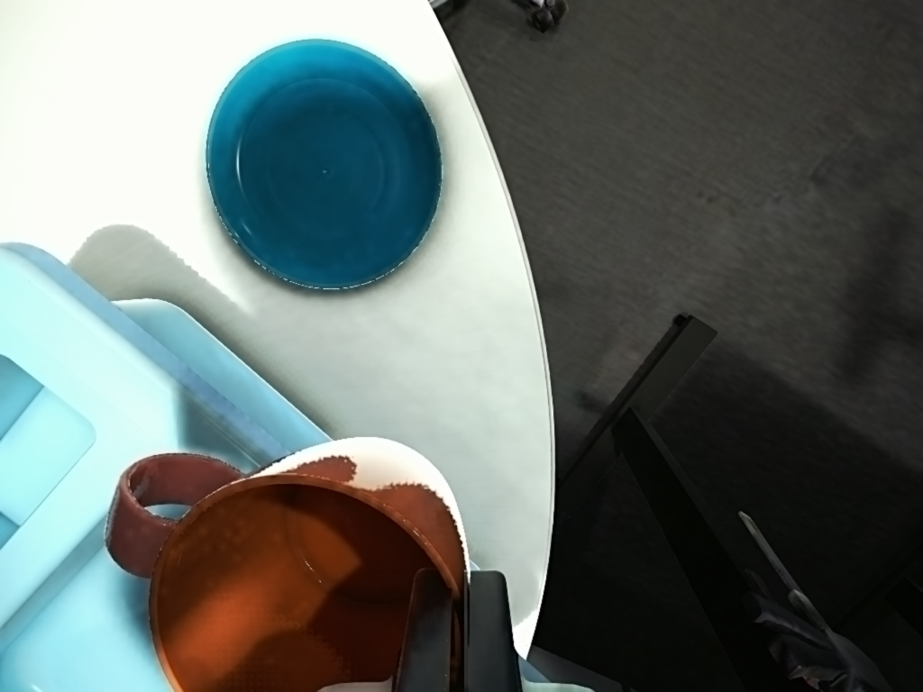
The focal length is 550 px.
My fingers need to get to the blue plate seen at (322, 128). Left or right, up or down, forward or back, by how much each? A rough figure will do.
It's 0.06 metres left, 0.13 metres up and 0.14 metres forward.

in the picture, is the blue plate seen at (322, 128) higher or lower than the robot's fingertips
The blue plate seen at (322, 128) is higher in the picture.

